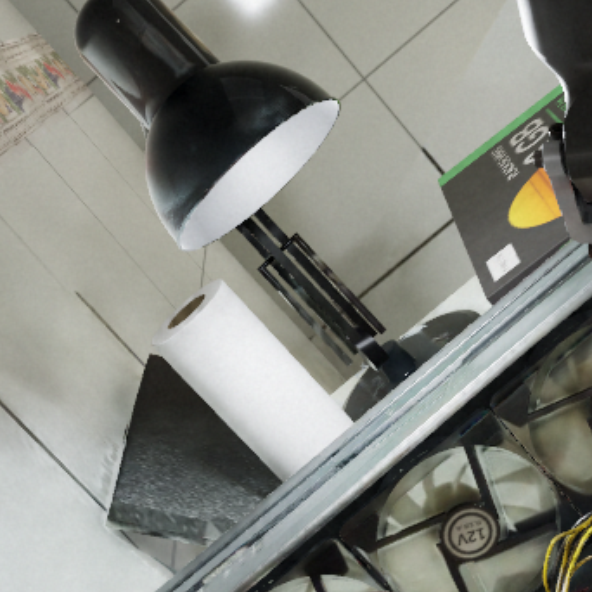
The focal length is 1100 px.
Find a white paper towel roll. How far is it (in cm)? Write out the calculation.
Position in the image: (248, 378)
Edges: (216, 413), (284, 348)
Span in pixels = √((284 - 216)² + (413 - 348)²) = 94 px
Real span ≈ 6.8 cm
Depth = focal length × real span / span in pixels = 1100 × 6.8 / 94 = 79.6 cm
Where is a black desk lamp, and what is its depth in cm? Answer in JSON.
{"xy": [231, 144], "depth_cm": 55.8}
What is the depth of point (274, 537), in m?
0.652
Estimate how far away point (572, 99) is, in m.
0.323
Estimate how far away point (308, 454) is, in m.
0.807
